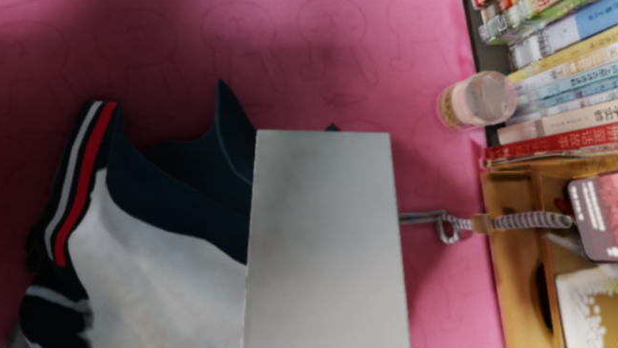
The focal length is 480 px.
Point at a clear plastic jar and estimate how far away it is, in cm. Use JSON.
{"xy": [467, 99], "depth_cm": 46.8}
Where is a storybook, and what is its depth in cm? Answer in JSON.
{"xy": [593, 78], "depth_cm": 40.6}
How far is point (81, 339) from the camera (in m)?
0.377
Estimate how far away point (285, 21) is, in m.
0.495
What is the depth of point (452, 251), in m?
0.500
